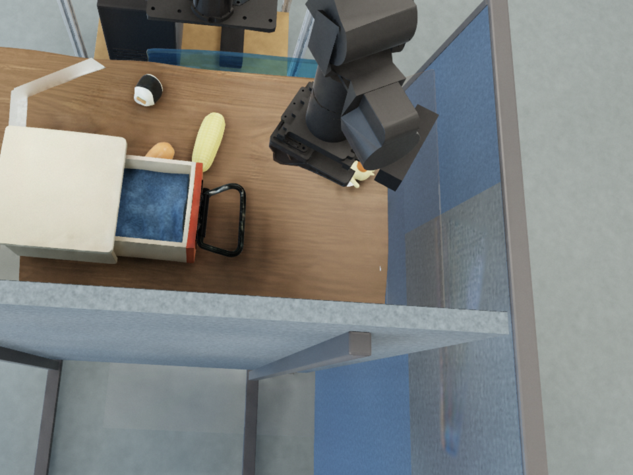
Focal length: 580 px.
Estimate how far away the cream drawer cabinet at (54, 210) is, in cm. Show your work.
Actual span: about 16.8 cm
Edges: (50, 258), (62, 130)
Apparent span = sqrt((62 - 50)^2 + (258 - 130)^2) = 129 px
Distance from the camera = focal length * actual span / apparent span = 580 * 16.8 / 129 = 75.5 cm
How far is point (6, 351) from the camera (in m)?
1.011
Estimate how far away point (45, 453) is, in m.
1.362
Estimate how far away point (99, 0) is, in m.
1.178
